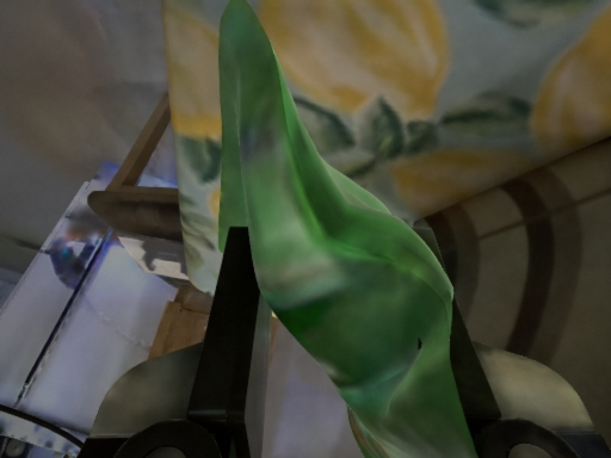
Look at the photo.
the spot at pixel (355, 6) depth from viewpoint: 15.8 centimetres
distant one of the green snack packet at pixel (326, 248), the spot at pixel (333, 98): the spot at pixel (333, 98)
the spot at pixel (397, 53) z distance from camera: 16.9 centimetres
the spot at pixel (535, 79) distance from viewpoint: 16.3 centimetres
